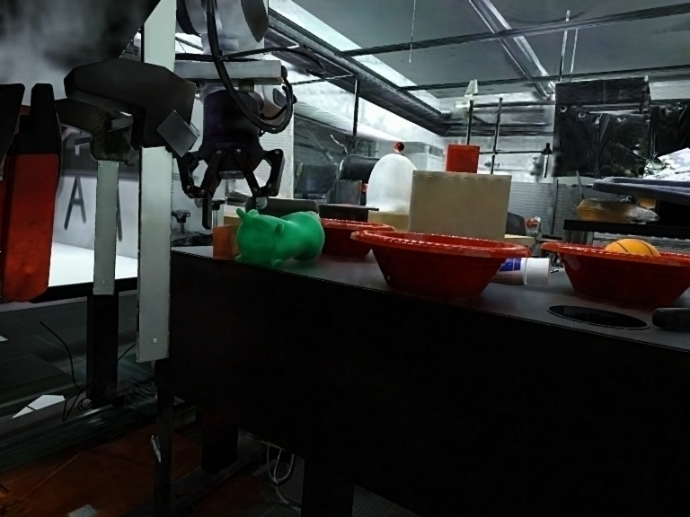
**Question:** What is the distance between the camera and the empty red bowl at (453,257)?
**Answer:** roughly 369 mm

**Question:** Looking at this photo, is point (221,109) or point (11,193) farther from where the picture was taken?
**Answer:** point (221,109)

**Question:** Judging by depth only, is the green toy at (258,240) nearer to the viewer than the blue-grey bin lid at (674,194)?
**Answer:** yes

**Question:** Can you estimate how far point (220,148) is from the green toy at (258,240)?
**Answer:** roughly 157 mm

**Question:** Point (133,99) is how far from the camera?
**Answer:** roughly 237 mm

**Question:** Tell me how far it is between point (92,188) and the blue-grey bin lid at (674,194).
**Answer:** roughly 1259 mm

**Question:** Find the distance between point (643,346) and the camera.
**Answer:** roughly 296 mm

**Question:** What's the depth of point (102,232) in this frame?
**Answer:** roughly 420 mm

